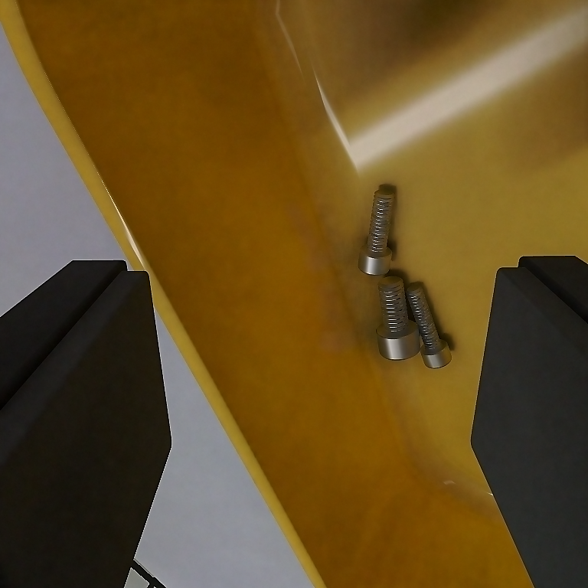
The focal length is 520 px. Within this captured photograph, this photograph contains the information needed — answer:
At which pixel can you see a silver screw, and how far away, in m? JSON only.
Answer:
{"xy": [399, 328], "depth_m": 0.152}

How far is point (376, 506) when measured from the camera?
0.174 metres

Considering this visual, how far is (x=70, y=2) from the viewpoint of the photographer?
85 millimetres

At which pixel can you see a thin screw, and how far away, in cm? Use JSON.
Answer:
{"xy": [434, 357], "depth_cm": 15.3}

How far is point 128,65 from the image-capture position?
0.313 ft

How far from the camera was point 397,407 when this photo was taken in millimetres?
179

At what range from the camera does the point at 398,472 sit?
184 mm

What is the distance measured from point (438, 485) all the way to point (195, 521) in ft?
0.636

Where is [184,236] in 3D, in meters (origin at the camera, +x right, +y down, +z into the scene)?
(-0.023, -0.012, 0.107)

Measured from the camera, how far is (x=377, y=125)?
12.9 cm

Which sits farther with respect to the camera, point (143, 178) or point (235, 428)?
point (235, 428)

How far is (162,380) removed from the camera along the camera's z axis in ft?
0.223

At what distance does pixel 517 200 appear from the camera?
125 millimetres

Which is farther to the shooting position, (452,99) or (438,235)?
(438,235)

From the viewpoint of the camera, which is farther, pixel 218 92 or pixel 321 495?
pixel 321 495

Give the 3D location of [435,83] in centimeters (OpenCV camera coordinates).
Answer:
(3.2, -4.8, 11.7)

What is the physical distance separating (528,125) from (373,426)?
0.102 metres

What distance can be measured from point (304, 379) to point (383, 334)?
0.095ft

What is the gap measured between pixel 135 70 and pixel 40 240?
0.485 feet
